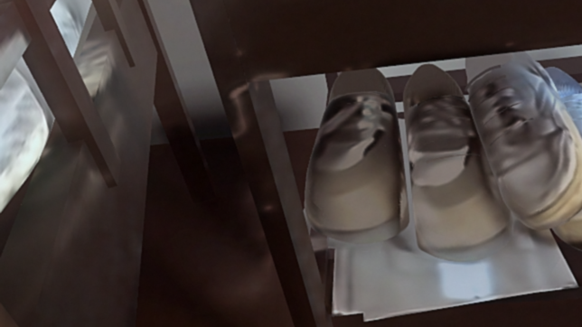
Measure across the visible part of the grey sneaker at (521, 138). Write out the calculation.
Real size: about 9.0 cm
Opposite edges: (485, 152), (572, 119)
Size in the image = sqrt((572 - 485)^2 + (152 - 119)^2) = 93 px
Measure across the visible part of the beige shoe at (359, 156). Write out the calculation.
Real size: about 9.8 cm
Opposite edges: (309, 162), (402, 152)
Size in the image = sqrt((402 - 309)^2 + (162 - 152)^2) = 94 px
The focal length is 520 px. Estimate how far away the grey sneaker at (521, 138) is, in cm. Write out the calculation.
Depth = focal length * real size / size in the image = 520 * 9.0 / 93 = 50.3 cm
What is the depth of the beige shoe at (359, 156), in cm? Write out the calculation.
Depth = focal length * real size / size in the image = 520 * 9.8 / 94 = 54.2 cm
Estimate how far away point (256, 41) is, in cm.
29.6
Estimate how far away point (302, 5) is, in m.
0.284
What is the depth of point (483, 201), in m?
0.478
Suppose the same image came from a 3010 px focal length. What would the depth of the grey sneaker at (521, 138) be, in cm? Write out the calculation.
Depth = focal length * real size / size in the image = 3010 * 9.0 / 93 = 291.3 cm
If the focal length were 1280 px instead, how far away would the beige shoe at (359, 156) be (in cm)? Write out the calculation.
Depth = focal length * real size / size in the image = 1280 * 9.8 / 94 = 133.4 cm
